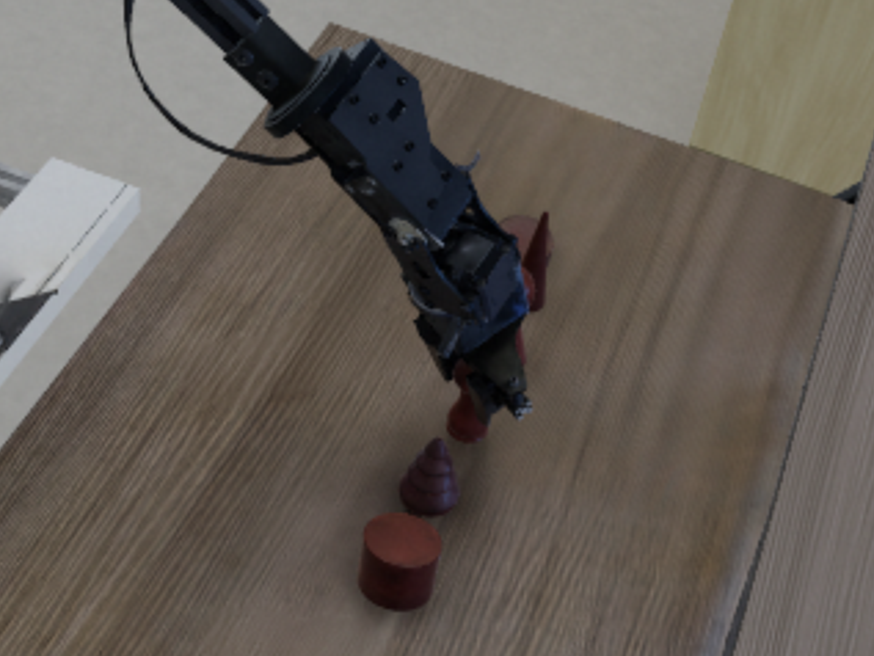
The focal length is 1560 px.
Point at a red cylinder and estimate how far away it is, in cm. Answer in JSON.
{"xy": [401, 549], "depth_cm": 81.3}
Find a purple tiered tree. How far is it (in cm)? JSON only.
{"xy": [417, 486], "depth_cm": 86.6}
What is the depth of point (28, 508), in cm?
82.5
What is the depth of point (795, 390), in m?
1.018
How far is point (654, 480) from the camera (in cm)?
93.9
